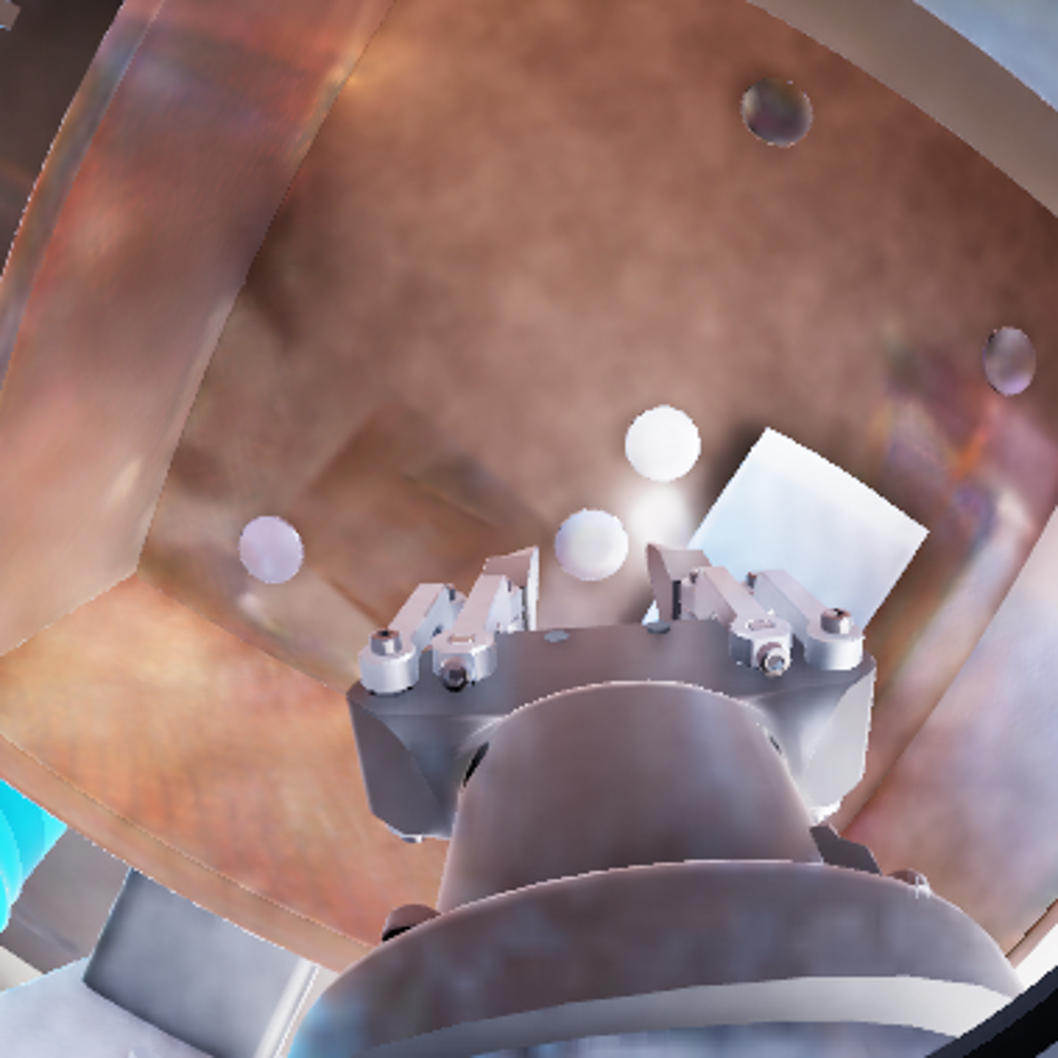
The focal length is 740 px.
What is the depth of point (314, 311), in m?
0.24
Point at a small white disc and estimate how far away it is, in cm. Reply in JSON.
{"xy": [582, 545], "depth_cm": 24.9}
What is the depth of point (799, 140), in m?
0.22
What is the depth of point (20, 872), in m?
0.57
